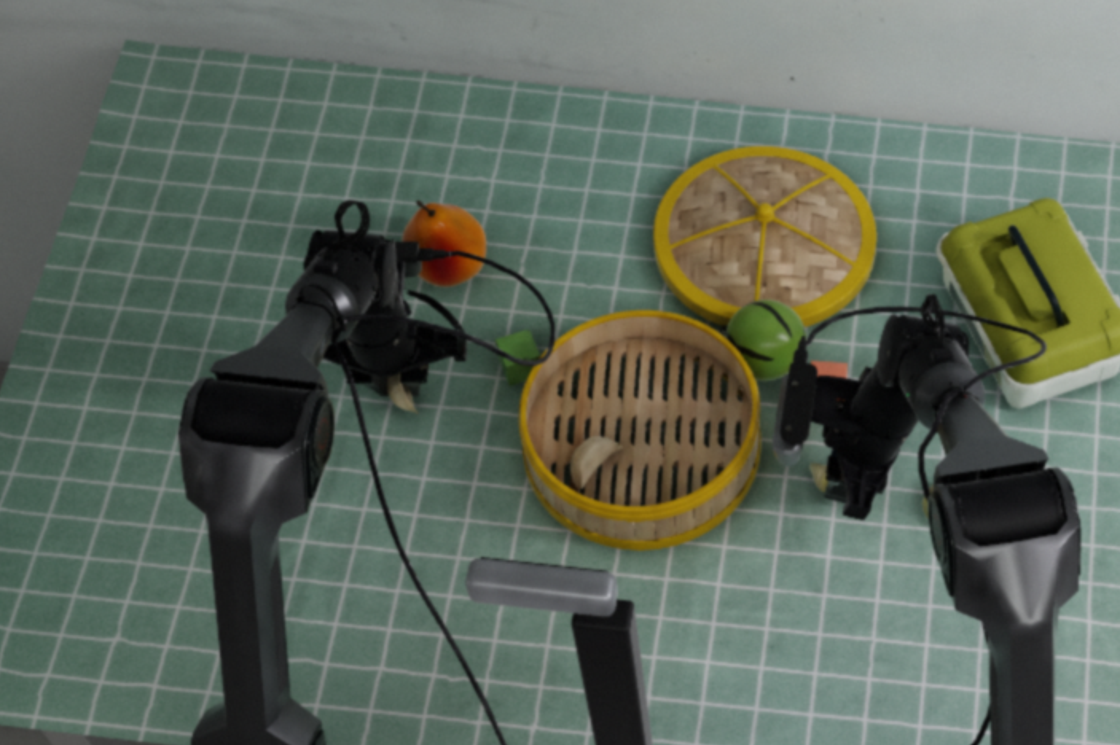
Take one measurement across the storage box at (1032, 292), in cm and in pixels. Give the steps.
Actual size ≈ 18.2 cm
Edge pixels: (992, 216), (1083, 386)
Apparent size = √((1083 - 992)² + (386 - 216)²) = 193 px
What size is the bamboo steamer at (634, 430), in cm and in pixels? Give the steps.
Actual size ≈ 21.3 cm
Edge pixels: (521, 435), (759, 425)
Apparent size = √((759 - 521)² + (435 - 425)²) = 238 px
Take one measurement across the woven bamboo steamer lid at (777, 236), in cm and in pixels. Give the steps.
Actual size ≈ 21.8 cm
Edge pixels: (653, 234), (876, 238)
Apparent size = √((876 - 653)² + (238 - 234)²) = 223 px
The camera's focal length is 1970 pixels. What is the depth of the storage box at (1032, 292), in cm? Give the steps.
Distance from the camera = focal length × actual size / apparent size = 1970 × 18.2 / 193 = 185.8 cm
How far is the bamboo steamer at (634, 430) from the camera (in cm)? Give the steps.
Distance from the camera = focal length × actual size / apparent size = 1970 × 21.3 / 238 = 176.3 cm
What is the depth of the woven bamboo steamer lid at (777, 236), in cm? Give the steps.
Distance from the camera = focal length × actual size / apparent size = 1970 × 21.8 / 223 = 192.6 cm
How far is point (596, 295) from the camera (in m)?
1.914
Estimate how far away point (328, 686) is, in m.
1.715
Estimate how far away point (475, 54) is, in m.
2.034
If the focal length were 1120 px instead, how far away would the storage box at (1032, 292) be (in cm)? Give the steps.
Distance from the camera = focal length × actual size / apparent size = 1120 × 18.2 / 193 = 105.6 cm
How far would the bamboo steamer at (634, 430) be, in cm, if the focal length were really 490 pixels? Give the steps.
Distance from the camera = focal length × actual size / apparent size = 490 × 21.3 / 238 = 43.9 cm
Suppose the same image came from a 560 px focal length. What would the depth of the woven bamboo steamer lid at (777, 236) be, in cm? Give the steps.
Distance from the camera = focal length × actual size / apparent size = 560 × 21.8 / 223 = 54.7 cm
